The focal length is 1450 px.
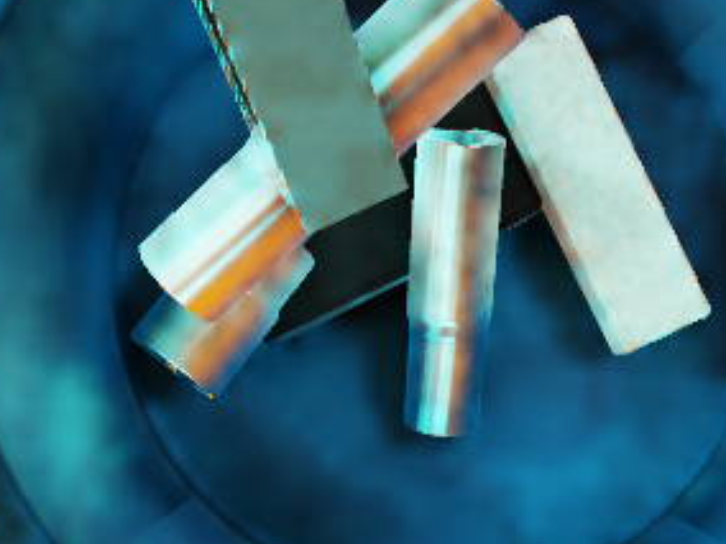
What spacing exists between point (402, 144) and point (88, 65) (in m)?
0.113

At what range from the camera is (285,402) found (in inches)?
15.50

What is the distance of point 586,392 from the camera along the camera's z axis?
0.395 m

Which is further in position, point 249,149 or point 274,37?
point 249,149

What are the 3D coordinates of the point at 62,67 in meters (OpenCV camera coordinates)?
(-0.069, -0.048, 0.345)

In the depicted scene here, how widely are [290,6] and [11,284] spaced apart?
0.124 m

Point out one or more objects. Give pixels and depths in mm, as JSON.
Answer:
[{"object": "rectangular block", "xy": [619, 269], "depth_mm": 375}, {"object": "deep socket", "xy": [463, 205], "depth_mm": 356}]

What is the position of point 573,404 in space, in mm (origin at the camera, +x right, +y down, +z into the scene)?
(58, 36, 395)

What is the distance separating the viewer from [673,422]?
39.2 cm

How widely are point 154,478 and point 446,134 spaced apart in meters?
0.113

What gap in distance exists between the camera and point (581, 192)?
377 millimetres

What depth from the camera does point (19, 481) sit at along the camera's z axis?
0.306 metres

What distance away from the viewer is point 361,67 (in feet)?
0.825

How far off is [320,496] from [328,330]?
4.4 cm

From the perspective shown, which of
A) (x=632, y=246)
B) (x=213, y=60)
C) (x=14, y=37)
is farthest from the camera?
(x=213, y=60)

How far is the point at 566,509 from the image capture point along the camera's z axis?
1.278ft

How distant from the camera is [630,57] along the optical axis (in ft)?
1.325

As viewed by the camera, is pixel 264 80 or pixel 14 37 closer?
pixel 264 80
